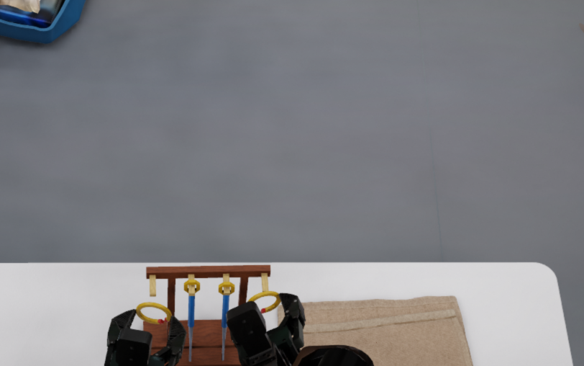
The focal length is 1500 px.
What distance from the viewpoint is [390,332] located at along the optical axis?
2.62m

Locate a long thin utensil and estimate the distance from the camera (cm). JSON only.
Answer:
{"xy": [226, 300], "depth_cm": 242.8}

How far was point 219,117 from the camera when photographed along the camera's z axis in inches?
154.92

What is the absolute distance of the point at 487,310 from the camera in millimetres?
2678

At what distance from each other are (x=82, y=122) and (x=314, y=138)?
0.60 m

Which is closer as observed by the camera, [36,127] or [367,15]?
[36,127]

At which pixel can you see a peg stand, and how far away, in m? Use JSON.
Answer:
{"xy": [177, 271], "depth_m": 2.412}

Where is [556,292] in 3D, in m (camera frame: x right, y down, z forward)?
(0.476, 0.198, 2.712)

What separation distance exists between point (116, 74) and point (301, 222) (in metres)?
0.67

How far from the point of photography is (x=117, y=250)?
3.66 m

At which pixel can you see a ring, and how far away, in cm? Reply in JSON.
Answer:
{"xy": [142, 316], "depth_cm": 239.1}

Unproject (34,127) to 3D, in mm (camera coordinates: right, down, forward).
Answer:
(-664, -144, 3871)

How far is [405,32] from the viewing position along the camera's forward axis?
13.669 feet

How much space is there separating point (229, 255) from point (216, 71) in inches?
23.53

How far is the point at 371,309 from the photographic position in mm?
2653

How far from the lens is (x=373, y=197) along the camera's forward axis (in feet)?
12.49

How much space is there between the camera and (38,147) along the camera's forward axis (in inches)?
150.88

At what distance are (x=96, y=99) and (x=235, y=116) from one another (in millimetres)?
367

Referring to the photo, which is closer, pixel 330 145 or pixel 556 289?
pixel 556 289

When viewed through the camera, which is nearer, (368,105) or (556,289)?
(556,289)
